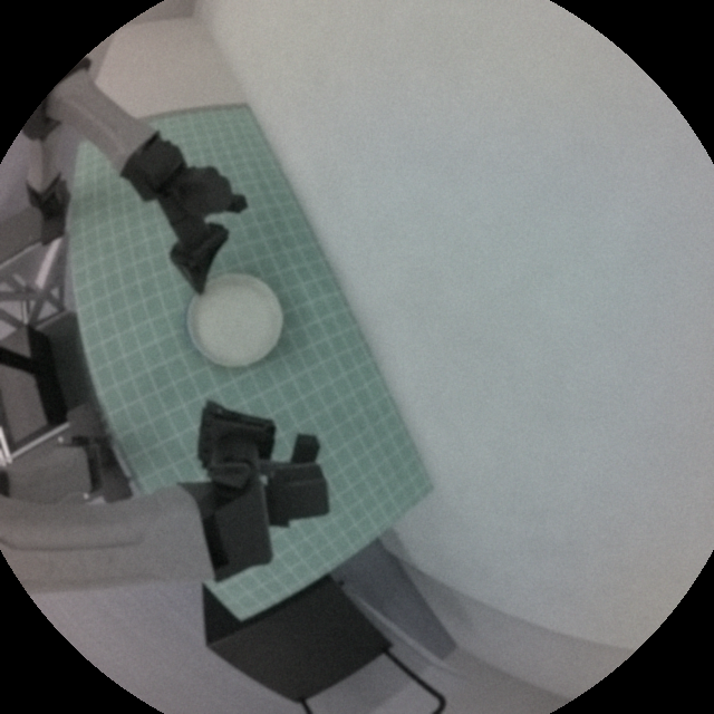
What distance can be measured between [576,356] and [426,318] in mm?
274

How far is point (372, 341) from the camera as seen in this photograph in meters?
0.672

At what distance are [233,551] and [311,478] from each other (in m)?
0.118

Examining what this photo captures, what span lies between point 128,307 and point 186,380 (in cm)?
20.5

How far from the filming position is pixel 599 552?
0.313 meters

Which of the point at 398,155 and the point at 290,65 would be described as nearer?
the point at 398,155

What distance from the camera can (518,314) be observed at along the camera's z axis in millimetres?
354

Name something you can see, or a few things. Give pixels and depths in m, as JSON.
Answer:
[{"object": "white plate", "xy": [243, 302], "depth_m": 0.508}]

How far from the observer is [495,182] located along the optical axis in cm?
29.0

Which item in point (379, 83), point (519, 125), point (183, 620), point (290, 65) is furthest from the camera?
point (183, 620)

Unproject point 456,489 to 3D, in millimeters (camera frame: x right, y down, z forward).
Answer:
(256, 339, 632)

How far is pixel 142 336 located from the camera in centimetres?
44.2

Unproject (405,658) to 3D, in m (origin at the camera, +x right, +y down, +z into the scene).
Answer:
(0.184, 1.146, 0.601)

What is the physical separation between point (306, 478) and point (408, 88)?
566 mm

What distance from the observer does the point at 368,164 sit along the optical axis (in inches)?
17.27

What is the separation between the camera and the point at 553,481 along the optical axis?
386 mm

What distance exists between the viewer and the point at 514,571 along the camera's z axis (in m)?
0.548

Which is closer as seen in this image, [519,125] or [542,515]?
[519,125]
